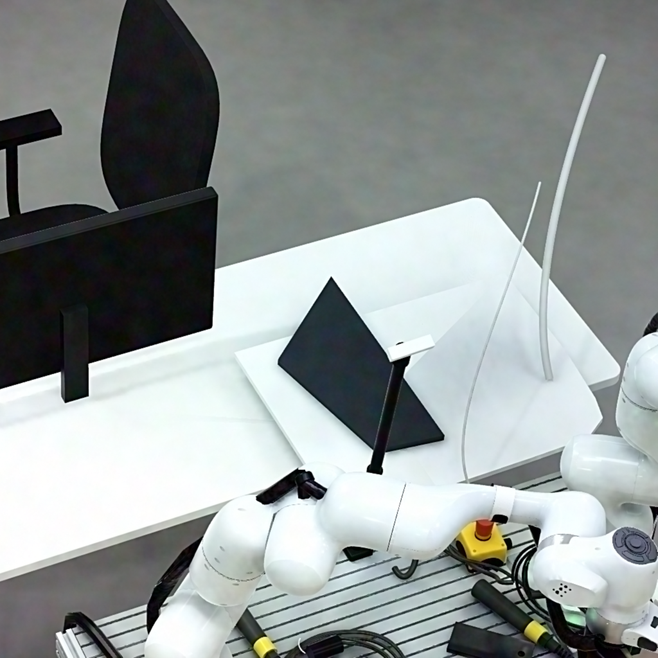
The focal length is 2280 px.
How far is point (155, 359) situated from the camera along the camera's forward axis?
455.4 centimetres

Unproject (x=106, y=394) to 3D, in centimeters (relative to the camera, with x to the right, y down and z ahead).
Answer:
(-43.6, 12.9, 447.4)

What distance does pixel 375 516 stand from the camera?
3323 mm

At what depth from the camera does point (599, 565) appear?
3296 millimetres

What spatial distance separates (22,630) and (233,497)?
3.145 ft

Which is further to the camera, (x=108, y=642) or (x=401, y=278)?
(x=401, y=278)

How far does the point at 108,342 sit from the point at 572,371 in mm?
924

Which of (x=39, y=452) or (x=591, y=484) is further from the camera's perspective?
(x=39, y=452)

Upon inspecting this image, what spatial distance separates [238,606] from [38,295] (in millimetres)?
881

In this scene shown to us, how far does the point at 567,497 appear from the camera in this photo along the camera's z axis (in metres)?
3.399

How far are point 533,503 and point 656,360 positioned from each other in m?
0.380

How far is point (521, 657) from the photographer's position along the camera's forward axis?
4.083 m

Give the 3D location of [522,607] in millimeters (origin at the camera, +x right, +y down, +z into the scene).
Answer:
(356, 512, 4183)

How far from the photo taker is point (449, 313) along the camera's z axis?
15.233ft

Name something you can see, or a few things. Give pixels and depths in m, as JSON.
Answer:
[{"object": "hand held enabling switch", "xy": [498, 607], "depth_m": 4.142}, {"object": "coil", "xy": [320, 645], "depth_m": 4.040}, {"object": "dark grey panel", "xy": [351, 380], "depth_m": 4.463}]

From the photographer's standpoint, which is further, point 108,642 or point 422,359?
point 422,359

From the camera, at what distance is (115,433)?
4.400 meters

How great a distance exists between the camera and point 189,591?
3637mm
